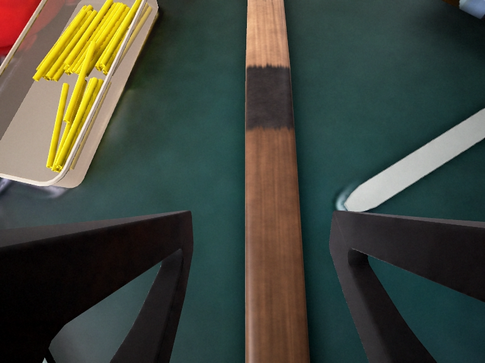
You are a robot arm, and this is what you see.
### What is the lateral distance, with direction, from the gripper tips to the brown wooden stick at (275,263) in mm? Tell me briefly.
It's 8 millimetres to the right.

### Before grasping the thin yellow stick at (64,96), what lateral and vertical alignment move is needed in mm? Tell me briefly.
Slide 121 millimetres to the left and 44 millimetres up.

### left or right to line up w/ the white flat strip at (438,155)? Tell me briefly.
That's right.

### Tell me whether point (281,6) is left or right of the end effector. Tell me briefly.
Looks like right.

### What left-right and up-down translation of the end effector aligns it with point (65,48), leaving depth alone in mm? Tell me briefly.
Adjust 128 millimetres to the left and 76 millimetres up.

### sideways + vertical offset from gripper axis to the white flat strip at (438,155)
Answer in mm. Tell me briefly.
You'd move 93 millimetres to the right and 15 millimetres up.

